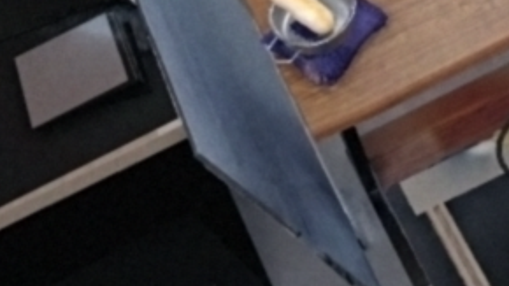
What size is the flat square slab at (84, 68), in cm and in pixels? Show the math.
Actual size ≈ 14.1 cm
Edges: (23, 91), (138, 49)
Size in pixels = √((138 − 23)² + (91 − 49)²) = 122 px
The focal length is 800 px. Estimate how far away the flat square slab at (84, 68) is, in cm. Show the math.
Distance = focal length × actual size ÷ size in pixels = 800 × 14.1 ÷ 122 = 92.5 cm
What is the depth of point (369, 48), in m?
0.910
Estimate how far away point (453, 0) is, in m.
0.920
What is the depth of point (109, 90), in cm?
91.0
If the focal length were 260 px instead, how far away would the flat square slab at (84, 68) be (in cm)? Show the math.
Distance = focal length × actual size ÷ size in pixels = 260 × 14.1 ÷ 122 = 30.0 cm
